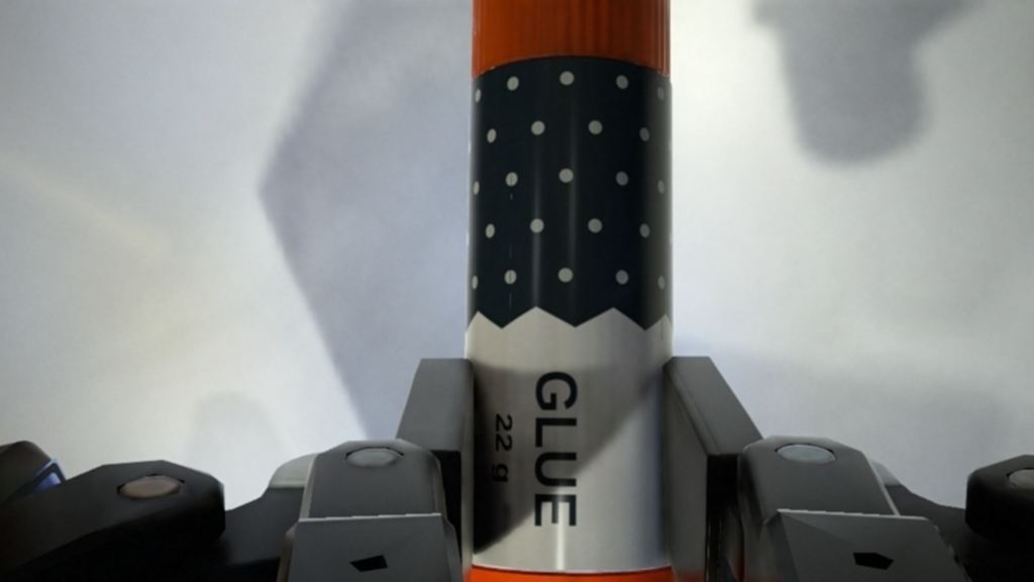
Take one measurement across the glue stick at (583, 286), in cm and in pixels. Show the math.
Real size ≈ 2.6 cm
Opposite edges: (466, 286), (673, 286)
Size in pixels = 673 − 466 = 207 px
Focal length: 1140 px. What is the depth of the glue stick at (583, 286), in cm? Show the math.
Depth = focal length × real size / size in pixels = 1140 × 2.6 / 207 = 14.3 cm
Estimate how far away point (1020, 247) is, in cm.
26.1
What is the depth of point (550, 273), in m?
0.135
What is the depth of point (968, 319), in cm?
27.2
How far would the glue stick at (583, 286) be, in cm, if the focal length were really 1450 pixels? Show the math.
Depth = focal length × real size / size in pixels = 1450 × 2.6 / 207 = 18.2 cm
